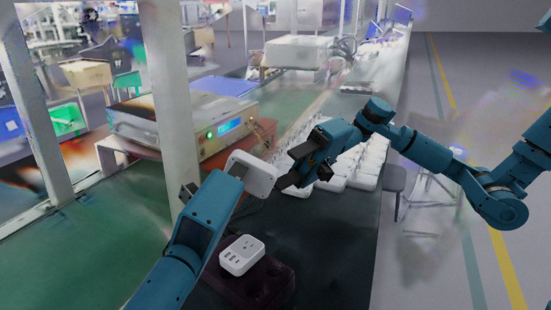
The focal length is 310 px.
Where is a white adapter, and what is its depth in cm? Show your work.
Position in the image: (237, 263)
Endpoints: (225, 269), (258, 239)
Size in pixels = √((258 - 225)² + (269 - 239)²) = 45 px
True size ≈ 8.7 cm
Distance from the camera = focal length × true size / size in pixels = 310 × 8.7 / 45 = 59.9 cm
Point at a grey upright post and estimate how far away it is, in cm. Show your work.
Position in the image: (166, 46)
Endpoints: (141, 27), (182, 20)
Size in pixels = √((182 - 141)² + (27 - 20)²) = 42 px
True size ≈ 7.1 cm
Distance from the camera = focal length × true size / size in pixels = 310 × 7.1 / 42 = 52.4 cm
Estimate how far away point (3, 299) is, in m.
0.613
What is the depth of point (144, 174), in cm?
104.6
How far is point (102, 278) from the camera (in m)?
0.653
